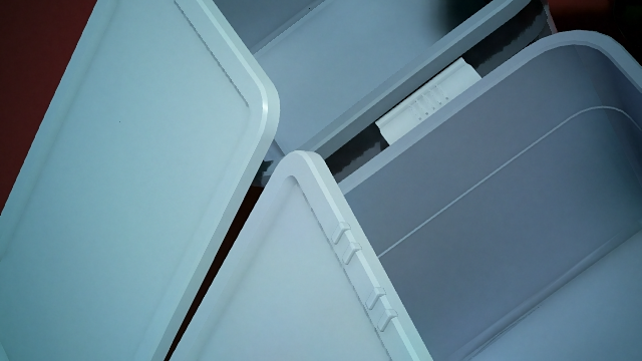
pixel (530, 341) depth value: 7.2 feet
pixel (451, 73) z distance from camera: 6.9 feet
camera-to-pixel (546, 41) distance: 6.7 feet
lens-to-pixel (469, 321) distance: 7.2 feet
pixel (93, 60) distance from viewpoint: 7.8 feet
